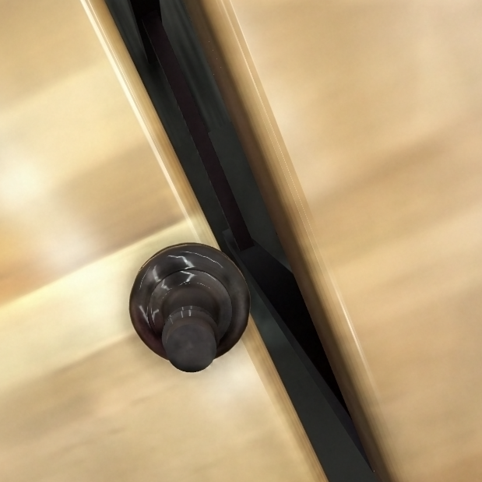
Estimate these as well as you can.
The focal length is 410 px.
For a straight-on approach to point (x=128, y=277), shift the end effector 2.1 cm to the left and 0.7 cm up.
For a straight-on approach to point (x=439, y=10), shift the end effector 6.7 cm to the right and 8.4 cm up.
For a straight-on approach to point (x=144, y=171), shift the end effector 1.6 cm to the left and 4.0 cm up.
Depth-wise, along the approach, point (x=128, y=277) lies in front of the fingers by 5.9 cm.
The forward offset of point (x=144, y=171) from the gripper's fingertips along the approach axis is 5.9 cm.
